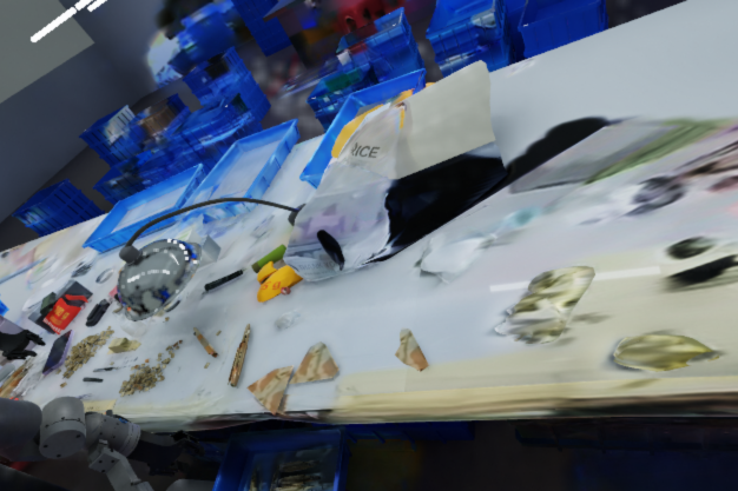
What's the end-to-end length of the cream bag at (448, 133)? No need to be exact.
~37 centimetres
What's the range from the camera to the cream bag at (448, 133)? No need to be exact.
~103 centimetres
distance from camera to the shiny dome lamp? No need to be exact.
~102 centimetres
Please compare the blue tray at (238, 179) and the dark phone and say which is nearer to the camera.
the dark phone
